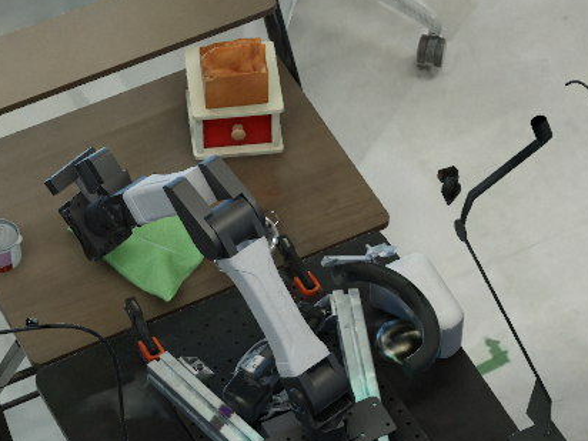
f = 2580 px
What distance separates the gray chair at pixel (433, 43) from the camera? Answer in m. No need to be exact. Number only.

5.3

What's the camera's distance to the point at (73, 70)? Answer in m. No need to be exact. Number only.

4.2

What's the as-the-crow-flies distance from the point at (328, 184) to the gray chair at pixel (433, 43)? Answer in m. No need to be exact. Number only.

1.2

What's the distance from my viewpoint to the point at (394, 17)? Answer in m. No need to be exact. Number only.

5.4

